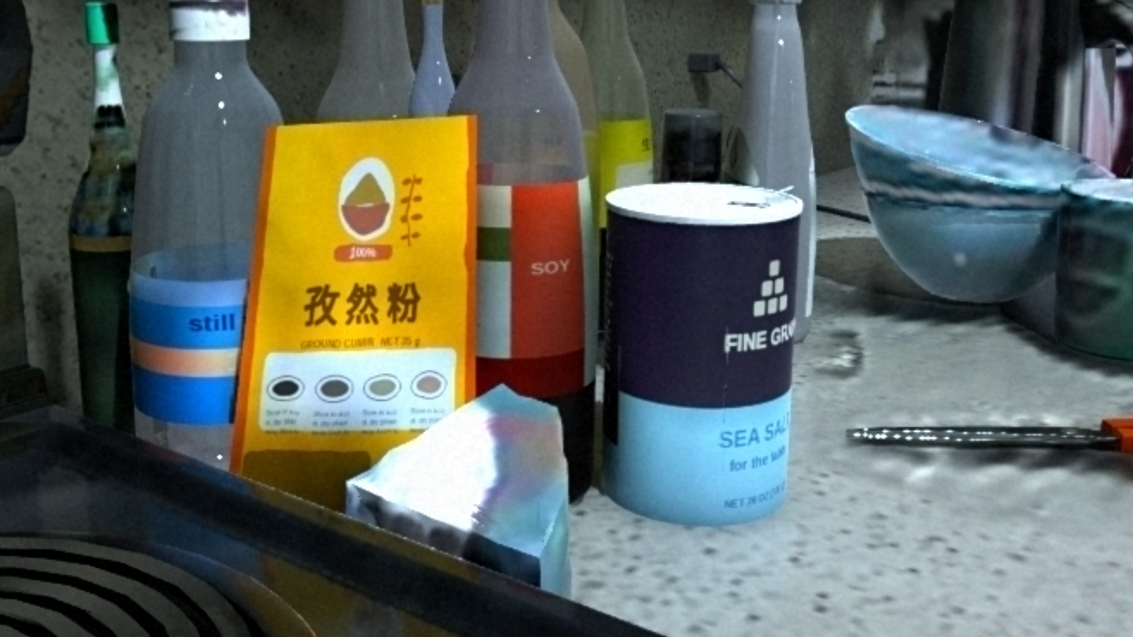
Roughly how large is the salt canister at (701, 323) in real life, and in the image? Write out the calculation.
Real size ≈ 15.5 cm
Edge pixels: (699, 526), (703, 182)
Size in pixels = √((703 - 699)² + (526 - 182)²) = 344 px
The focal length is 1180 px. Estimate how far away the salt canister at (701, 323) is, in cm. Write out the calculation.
Distance = focal length × real size / size in pixels = 1180 × 15.5 / 344 = 53.2 cm
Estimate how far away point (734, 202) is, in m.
0.523
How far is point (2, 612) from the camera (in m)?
0.328
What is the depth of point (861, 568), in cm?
47.6
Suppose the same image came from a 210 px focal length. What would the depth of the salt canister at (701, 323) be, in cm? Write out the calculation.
Distance = focal length × real size / size in pixels = 210 × 15.5 / 344 = 9.5 cm
